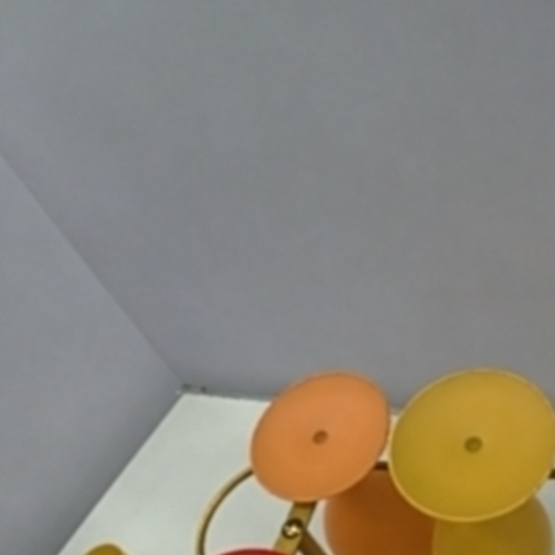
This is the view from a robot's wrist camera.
Looking through the camera, the yellow wine glass at (499, 530) is about 197 mm away.
The range from the camera to the surface at (502, 527) is 197 mm.
When the surface at (357, 406) and the surface at (126, 548) are compared by camera distance, the farther is the surface at (126, 548).
In this photo, of the surface at (387, 481) and the surface at (359, 442), the one closer to the camera is the surface at (359, 442).
From the lens, the surface at (241, 468) is about 710 mm away.
The camera sees the surface at (365, 471) at a depth of 194 mm.
